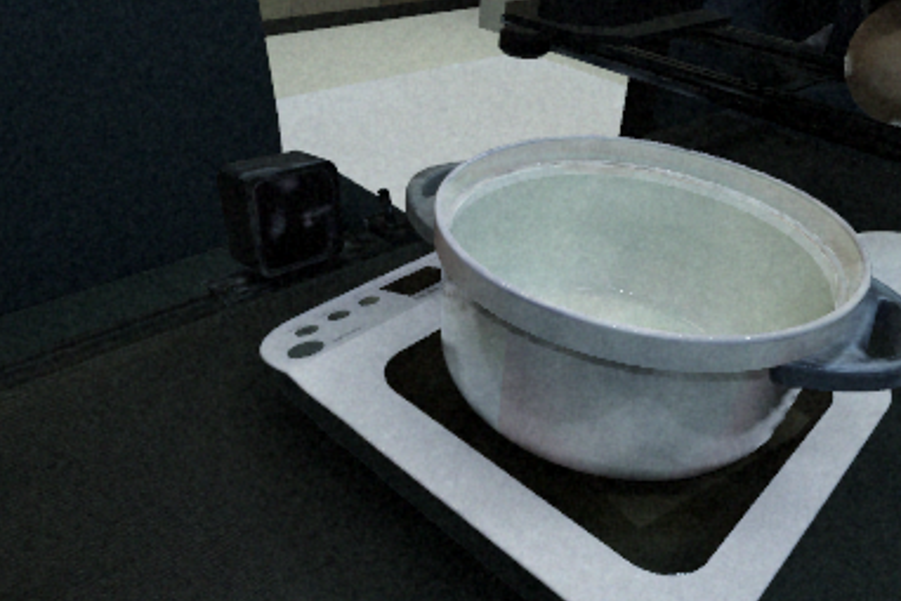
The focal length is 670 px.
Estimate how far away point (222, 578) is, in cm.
19.5
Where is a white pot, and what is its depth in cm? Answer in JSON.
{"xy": [701, 269], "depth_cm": 23.9}
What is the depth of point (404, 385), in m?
0.21
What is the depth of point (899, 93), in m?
0.23
